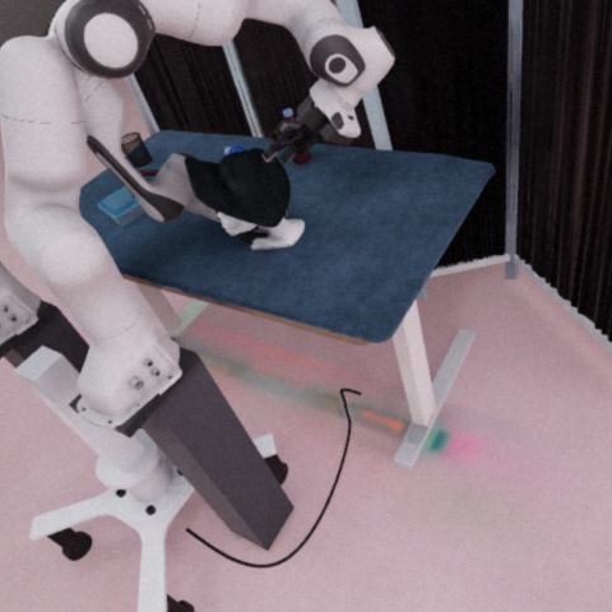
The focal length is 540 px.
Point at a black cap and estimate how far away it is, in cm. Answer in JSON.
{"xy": [262, 181], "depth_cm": 117.0}
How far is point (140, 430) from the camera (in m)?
1.488
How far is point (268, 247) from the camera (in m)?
1.355
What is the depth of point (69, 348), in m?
1.421
